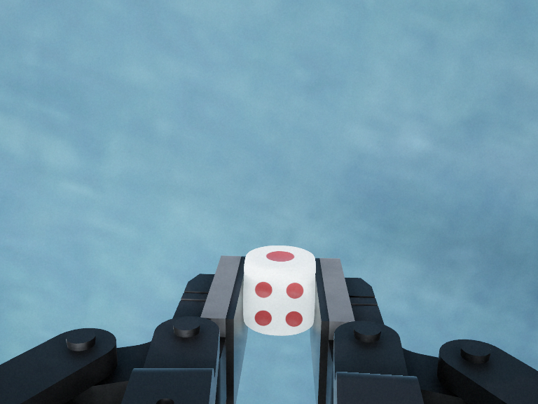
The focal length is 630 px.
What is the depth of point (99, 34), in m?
0.212
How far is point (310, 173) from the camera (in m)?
0.222
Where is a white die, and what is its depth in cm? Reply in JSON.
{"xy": [292, 303], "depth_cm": 14.5}
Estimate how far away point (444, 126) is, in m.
0.216
